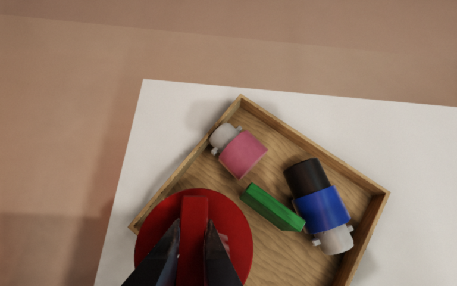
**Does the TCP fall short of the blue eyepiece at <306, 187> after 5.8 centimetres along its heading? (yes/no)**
No.

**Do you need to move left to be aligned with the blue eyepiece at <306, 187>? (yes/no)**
No.

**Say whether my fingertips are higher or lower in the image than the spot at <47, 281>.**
Higher.

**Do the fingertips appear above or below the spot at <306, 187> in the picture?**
Below.

